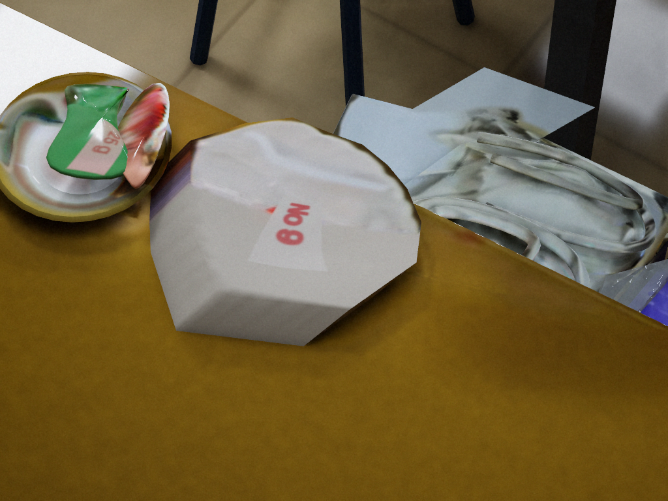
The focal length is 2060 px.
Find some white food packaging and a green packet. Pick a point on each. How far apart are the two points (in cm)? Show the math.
White food packaging: at (351, 224), depth ≈ 171.1 cm
Green packet: at (93, 127), depth ≈ 174.0 cm
Difference in the image plane ≈ 23.2 cm
Depth difference = 174.0 - 171.1 = 2.9 cm
Total distance = sqrt(difference in the image plane^2 + depth difference^2) = sqrt(23.2^2 + 2.9^2) = 23.4 cm
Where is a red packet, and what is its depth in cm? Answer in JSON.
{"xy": [141, 143], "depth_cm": 173.1}
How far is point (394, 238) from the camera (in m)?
1.699
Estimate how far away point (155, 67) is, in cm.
286.9
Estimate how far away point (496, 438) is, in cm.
162.6
